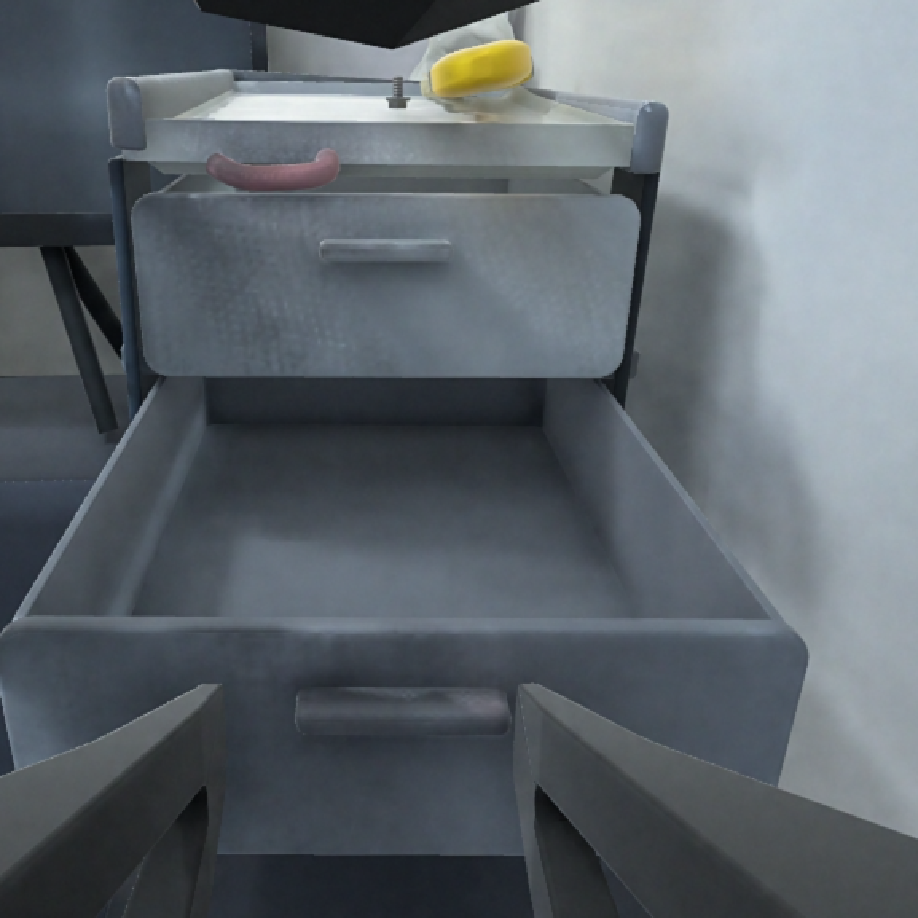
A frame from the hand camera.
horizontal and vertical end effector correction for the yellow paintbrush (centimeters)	2 to the right; 9 up
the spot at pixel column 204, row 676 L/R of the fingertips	left
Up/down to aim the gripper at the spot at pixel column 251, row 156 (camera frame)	up
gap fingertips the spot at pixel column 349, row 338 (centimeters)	11
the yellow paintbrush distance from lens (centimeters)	16
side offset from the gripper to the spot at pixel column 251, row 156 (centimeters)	3 to the left
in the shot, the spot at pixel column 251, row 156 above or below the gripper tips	above
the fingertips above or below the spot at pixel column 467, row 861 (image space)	above
